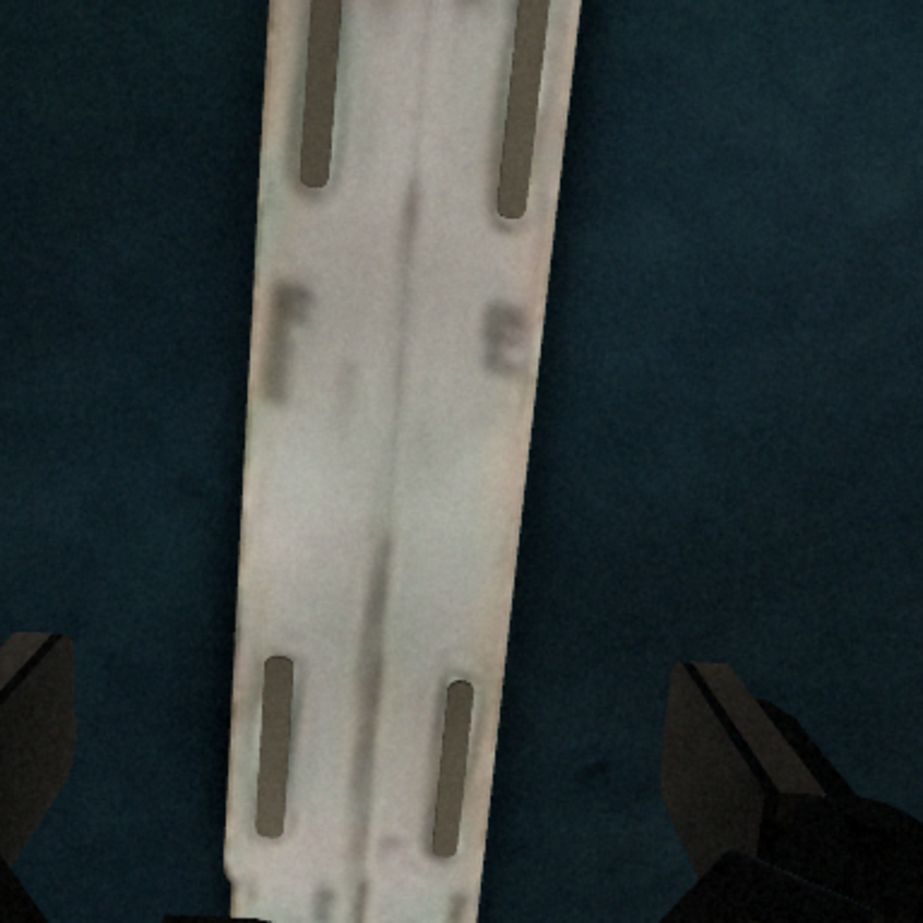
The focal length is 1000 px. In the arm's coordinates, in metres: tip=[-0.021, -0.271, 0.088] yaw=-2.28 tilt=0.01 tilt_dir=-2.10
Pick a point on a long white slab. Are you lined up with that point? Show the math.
Long white slab: pixel (371, 597)
Where the gripper would land: (382, 555)
Gap right in the picture ≈ -0.002 m
Gap up in the picture ≈ -0.008 m
Picture right, in the arm's axes = (cos(yaw), sin(yaw)) = (cos(-2.28), sin(-2.28)) = (-0.651, -0.759)
Picture up, in the arm's axes = (-sin(yaw), cos(yaw)) = (0.759, -0.651)
Move = gap right × picture right + gap up × picture up = -0.002 × (-0.651, -0.759) + (-0.008) × (0.759, -0.651) = (-0.005, 0.007) m
Goal = tip + move = (-0.021, -0.271) + (-0.005, 0.007) = (-0.026, -0.264) m
Distance to move = √((-0.005)² + 0.007²) = 0.009 m
Lined up (within 0.02 m)? 0.009 < 0.02, so yes
